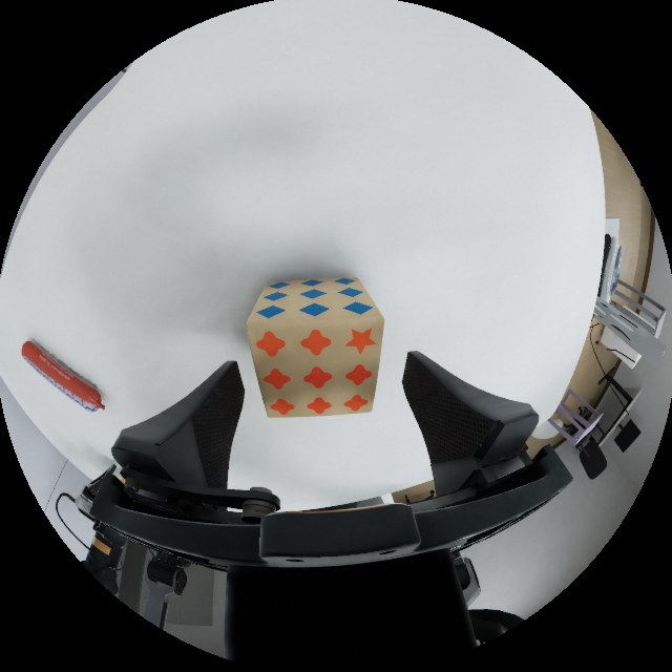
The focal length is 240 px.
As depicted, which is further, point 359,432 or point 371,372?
point 359,432

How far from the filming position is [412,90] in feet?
0.259

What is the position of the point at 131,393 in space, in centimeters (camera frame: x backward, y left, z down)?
(-16.9, 20.6, 5.8)

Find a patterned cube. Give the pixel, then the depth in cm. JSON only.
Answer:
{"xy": [328, 328], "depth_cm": 9.1}

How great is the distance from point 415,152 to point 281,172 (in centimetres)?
7.7

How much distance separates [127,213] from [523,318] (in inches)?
12.86

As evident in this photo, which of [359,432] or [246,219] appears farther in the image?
[359,432]

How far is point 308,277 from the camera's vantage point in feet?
0.449

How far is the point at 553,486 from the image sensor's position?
4.0 centimetres

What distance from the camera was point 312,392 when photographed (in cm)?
10.8

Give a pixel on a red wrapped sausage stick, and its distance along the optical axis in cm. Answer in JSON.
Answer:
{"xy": [82, 391], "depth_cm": 14.1}

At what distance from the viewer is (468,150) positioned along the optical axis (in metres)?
0.100

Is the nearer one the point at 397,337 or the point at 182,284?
the point at 182,284

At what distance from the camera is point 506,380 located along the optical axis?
0.211m

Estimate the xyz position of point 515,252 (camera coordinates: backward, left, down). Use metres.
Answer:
(-0.137, -0.139, -0.065)

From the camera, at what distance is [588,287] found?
0.160 m

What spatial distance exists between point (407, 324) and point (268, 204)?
120 millimetres

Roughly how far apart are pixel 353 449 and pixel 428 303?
6.80 inches

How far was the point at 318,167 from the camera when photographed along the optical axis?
105mm
